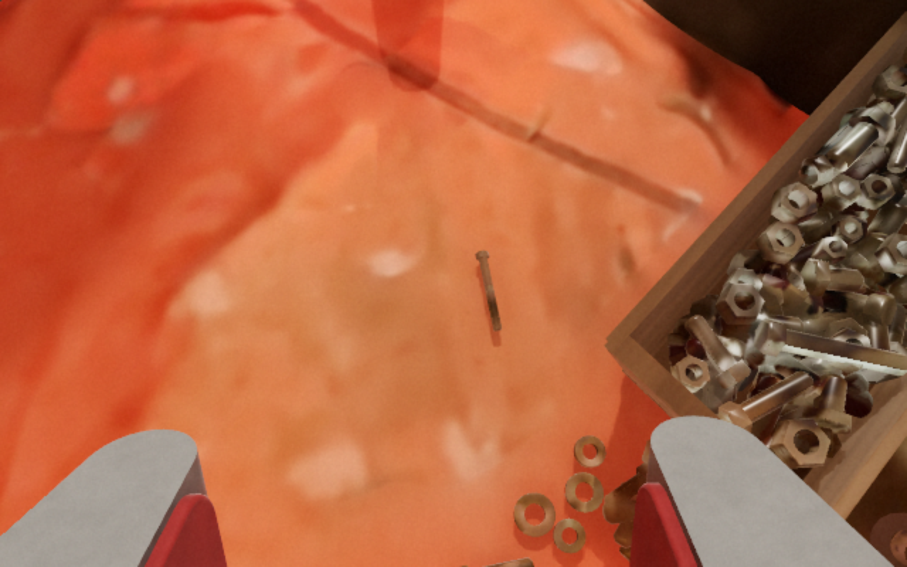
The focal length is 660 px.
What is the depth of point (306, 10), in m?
0.26
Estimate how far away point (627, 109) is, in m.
0.26
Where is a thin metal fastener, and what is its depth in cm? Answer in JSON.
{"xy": [481, 258], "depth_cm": 22.9}
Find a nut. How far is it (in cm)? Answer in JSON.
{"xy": [828, 251], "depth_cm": 19.6}
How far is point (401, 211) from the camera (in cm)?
24.1
